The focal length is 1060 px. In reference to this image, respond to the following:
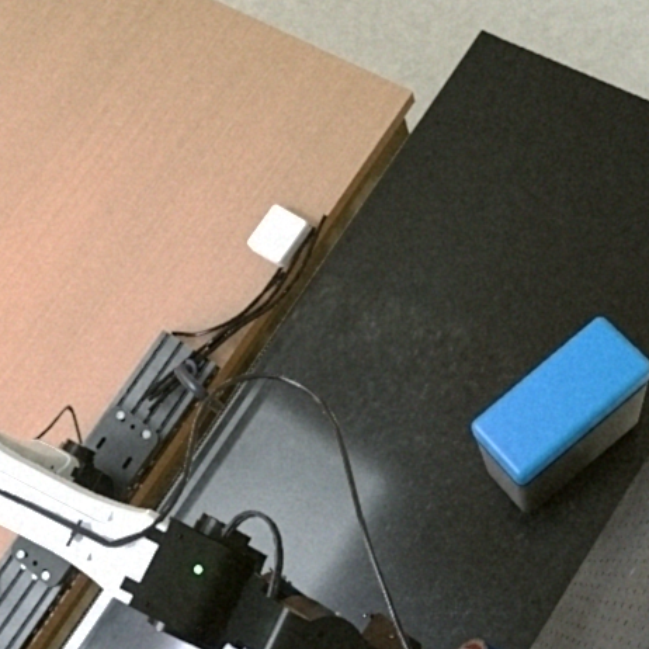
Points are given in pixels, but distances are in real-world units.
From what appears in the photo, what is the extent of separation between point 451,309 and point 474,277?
0.145ft

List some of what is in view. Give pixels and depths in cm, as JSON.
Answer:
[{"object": "storage case", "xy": [534, 467], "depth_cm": 90.5}]

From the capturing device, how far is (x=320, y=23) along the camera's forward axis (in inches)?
87.32

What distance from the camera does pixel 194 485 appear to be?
116.6cm

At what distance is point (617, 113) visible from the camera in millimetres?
1202

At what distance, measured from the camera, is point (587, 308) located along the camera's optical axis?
3.738ft

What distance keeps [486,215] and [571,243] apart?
96 millimetres

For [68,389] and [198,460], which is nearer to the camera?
[198,460]

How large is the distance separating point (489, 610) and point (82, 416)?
0.507 meters

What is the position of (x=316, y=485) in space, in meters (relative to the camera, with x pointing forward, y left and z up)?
(1.138, 0.009, -0.170)

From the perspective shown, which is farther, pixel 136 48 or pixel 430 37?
pixel 430 37

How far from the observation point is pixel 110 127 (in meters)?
1.363

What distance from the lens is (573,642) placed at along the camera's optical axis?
2.930 feet

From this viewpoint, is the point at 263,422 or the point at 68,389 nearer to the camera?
the point at 263,422

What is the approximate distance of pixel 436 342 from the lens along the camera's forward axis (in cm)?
116.1

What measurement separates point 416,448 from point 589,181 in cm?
35.1

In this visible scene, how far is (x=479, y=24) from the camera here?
7.014 feet

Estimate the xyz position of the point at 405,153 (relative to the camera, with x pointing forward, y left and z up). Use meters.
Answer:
(1.240, -0.094, 0.199)
